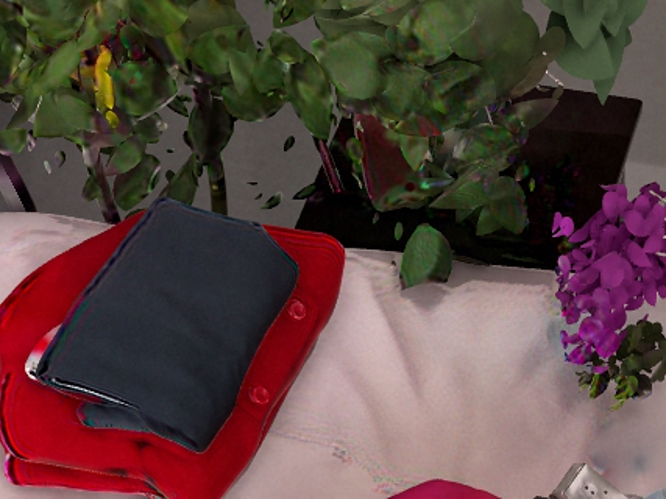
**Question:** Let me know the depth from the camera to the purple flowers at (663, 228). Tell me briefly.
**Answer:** Depth: 2.77 metres.

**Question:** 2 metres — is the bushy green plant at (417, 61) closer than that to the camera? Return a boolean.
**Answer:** False

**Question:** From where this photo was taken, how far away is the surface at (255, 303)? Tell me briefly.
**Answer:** Depth: 2.78 metres.

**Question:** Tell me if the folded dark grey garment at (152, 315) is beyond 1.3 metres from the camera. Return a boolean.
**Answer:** True

